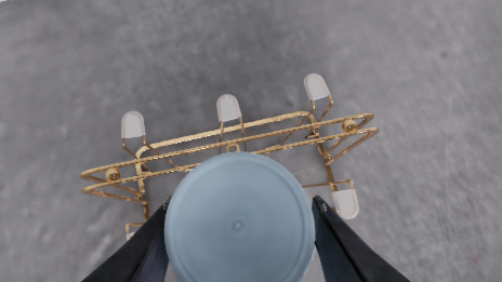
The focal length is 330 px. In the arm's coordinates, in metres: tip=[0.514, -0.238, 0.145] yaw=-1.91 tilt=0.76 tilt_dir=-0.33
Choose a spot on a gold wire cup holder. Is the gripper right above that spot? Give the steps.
Gold wire cup holder: at (226, 109)
Going straight down, the gripper lands at: (242, 208)
Error right in the picture ≈ -0.014 m
Error up in the picture ≈ 0.082 m
Picture right, in the arm's axes = (cos(yaw), sin(yaw)) = (cos(-1.91), sin(-1.91)) = (-0.333, -0.943)
Picture up, in the arm's axes = (-sin(yaw), cos(yaw)) = (0.943, -0.333)
Move = error right × picture right + error up × picture up = -0.014 × (-0.333, -0.943) + 0.082 × (0.943, -0.333) = (0.082, -0.014) m
Goal = tip + move = (0.514, -0.238) + (0.082, -0.014) = (0.596, -0.252) m
Length of the move = √(0.082² + (-0.014)²) = 0.083 m
Lined up (within 0.02 m)? 0.083 ≥ 0.02, so no
